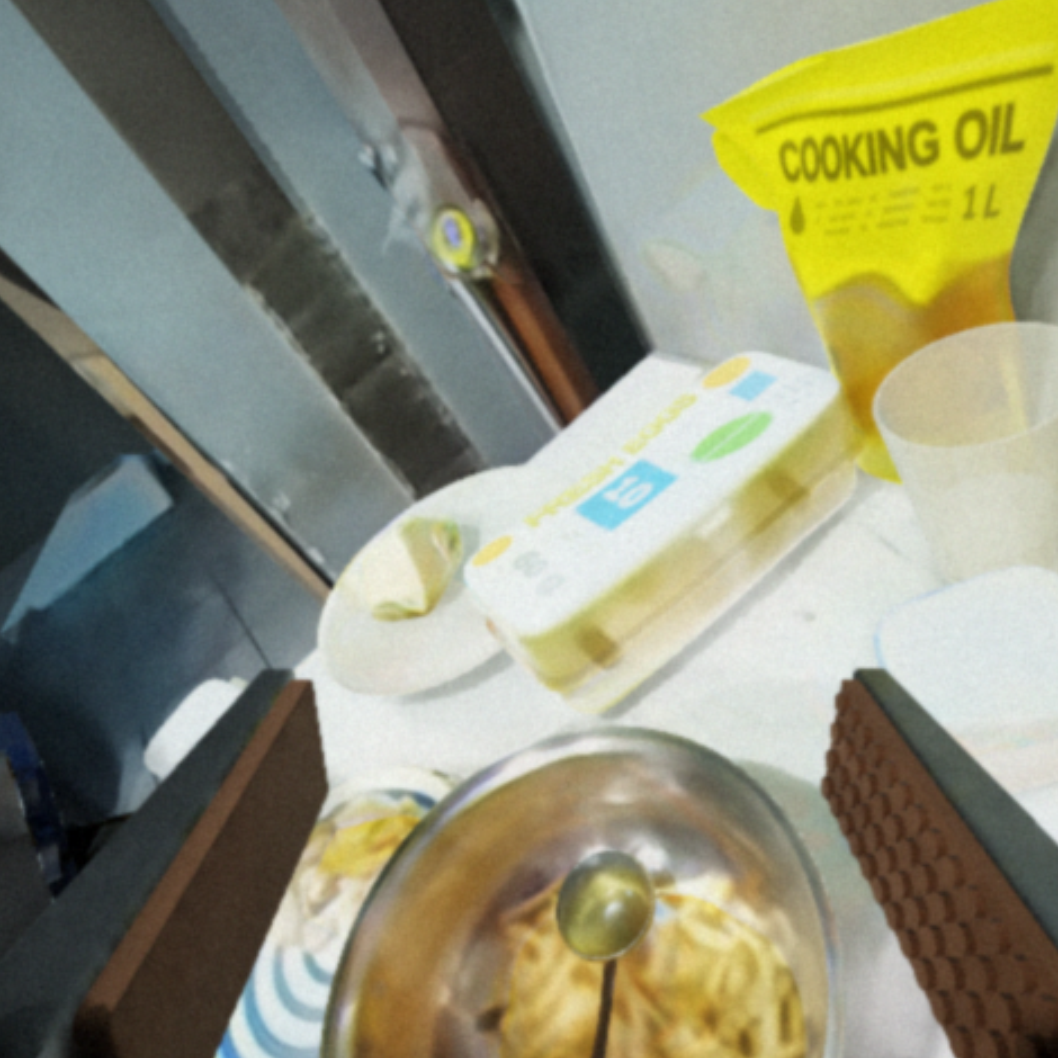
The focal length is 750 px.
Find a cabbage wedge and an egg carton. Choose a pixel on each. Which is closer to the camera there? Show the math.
Cabbage wedge: at (404, 552), depth ≈ 59.5 cm
Egg carton: at (575, 563), depth ≈ 42.0 cm
Depths: 42.0 < 59.5
Closer to the camera: egg carton
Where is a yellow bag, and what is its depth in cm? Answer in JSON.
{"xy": [870, 208], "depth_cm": 35.2}
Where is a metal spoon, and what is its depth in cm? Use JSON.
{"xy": [613, 885], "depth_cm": 37.6}
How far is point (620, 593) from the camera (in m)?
0.419
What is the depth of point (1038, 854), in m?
0.073
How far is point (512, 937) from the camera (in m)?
0.387
